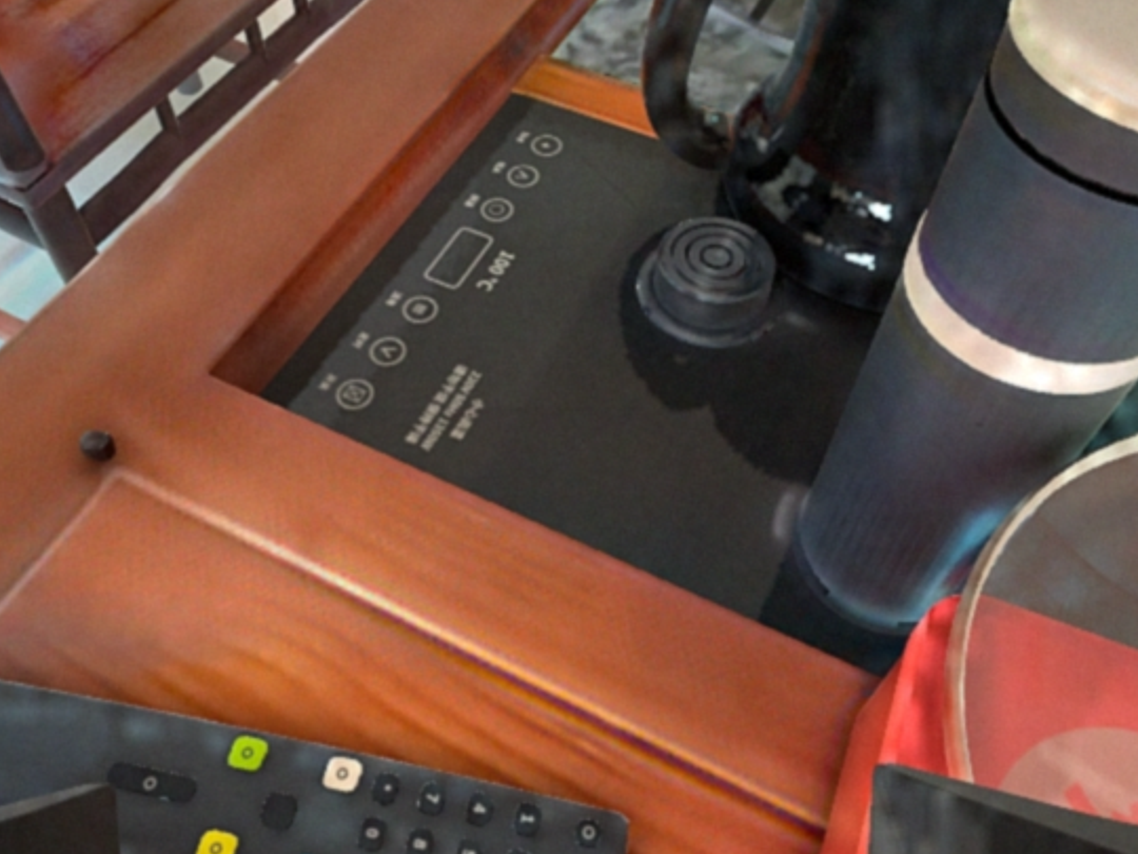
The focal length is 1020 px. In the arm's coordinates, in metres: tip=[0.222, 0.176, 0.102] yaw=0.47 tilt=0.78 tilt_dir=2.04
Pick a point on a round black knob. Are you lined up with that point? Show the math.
Round black knob: pixel (723, 294)
Where the gripper would land if it went straight down: below the picture
Error right in the picture ≈ 0.072 m
Error up in the picture ≈ 0.220 m
Picture right, in the arm's axes = (cos(yaw), sin(yaw)) = (cos(0.47), sin(0.47)) = (0.892, 0.453)
Picture up, in the arm's axes = (-sin(yaw), cos(yaw)) = (-0.453, 0.892)
Move = error right × picture right + error up × picture up = 0.072 × (0.892, 0.453) + 0.220 × (-0.453, 0.892) = (-0.035, 0.229) m
New position = tip + move = (0.222, 0.176) + (-0.035, 0.229) = (0.187, 0.405) m
Distance to move = √((-0.035)² + 0.229²) = 0.232 m
Lined up (within 0.02 m)? 0.232 ≥ 0.02, so no
